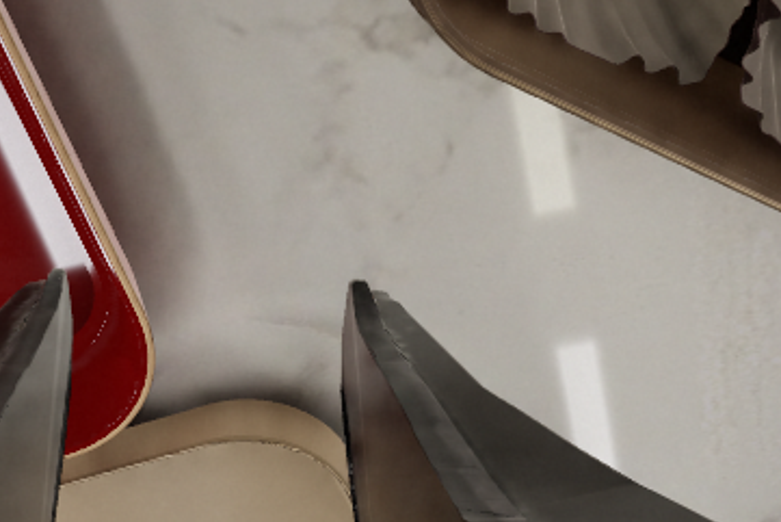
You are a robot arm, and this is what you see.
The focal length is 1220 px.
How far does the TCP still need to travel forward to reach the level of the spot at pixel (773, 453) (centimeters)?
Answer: 3.5 cm
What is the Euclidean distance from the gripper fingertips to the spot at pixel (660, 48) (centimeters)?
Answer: 8.3 cm
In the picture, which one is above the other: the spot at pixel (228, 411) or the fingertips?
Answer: the fingertips
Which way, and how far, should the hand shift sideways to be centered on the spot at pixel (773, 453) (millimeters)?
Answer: 120 mm to the right
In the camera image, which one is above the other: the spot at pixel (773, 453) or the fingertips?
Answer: the fingertips
